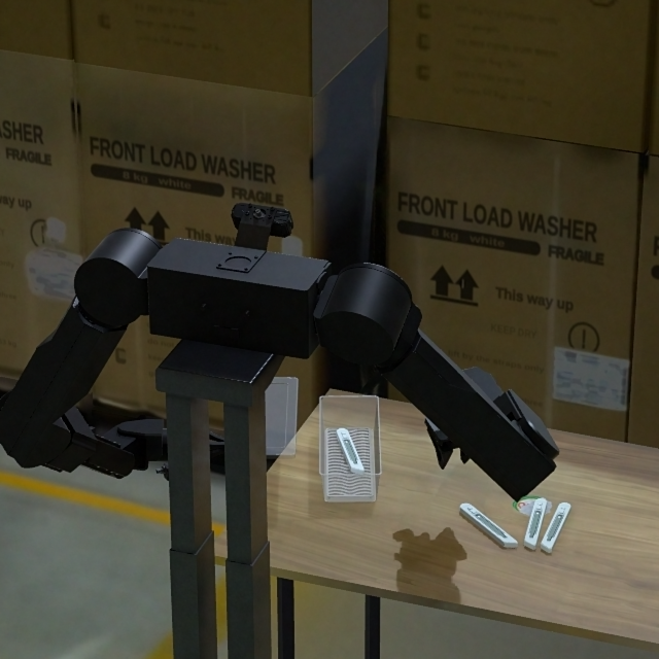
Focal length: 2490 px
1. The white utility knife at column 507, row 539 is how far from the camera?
426 cm
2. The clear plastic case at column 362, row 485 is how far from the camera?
436 cm
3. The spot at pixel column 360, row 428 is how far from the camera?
460 cm
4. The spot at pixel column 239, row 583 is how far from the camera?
386 cm
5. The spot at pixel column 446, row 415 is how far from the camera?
380 cm
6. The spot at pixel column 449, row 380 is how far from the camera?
378 cm
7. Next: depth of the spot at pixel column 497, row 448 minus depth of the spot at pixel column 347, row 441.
-70 cm
